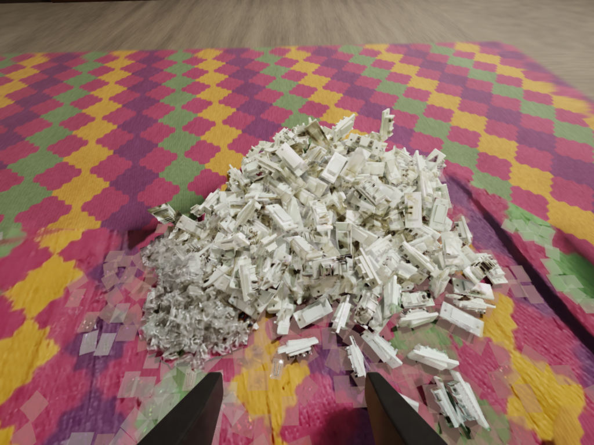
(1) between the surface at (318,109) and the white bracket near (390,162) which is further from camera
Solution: The surface at (318,109)
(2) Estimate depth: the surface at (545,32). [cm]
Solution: 94.4 cm
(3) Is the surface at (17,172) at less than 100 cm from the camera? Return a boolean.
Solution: True
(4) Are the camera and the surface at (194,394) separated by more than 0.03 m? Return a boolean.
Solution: True
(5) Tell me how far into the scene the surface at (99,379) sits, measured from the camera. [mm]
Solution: 288 mm
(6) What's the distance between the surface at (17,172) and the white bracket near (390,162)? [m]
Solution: 0.828 m
